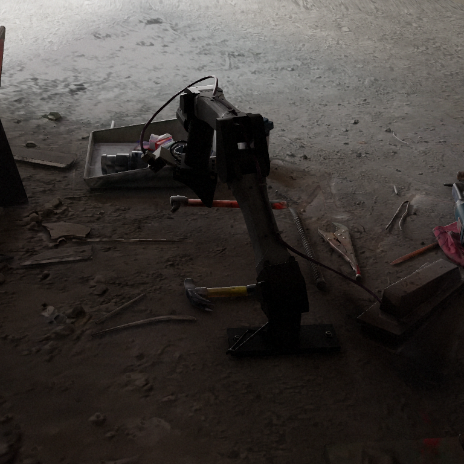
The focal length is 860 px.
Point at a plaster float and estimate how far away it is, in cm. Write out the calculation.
Position in the image: (424, 286)
Endpoints: (397, 281), (426, 317)
Size in the image = sqrt((426 - 397)**2 + (317 - 281)**2) = 46 px
True size ~ 9.0 cm
Depth = focal length * true size / size in the image = 860 * 9.0 / 46 = 168.3 cm
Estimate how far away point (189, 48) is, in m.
3.21
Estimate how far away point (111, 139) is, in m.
2.41
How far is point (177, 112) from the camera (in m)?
1.98
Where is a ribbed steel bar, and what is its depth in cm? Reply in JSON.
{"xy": [306, 243], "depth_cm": 195.3}
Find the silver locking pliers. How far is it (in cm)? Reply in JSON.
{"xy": [345, 250], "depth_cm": 194.1}
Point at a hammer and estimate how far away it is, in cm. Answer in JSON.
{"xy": [177, 199], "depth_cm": 199.7}
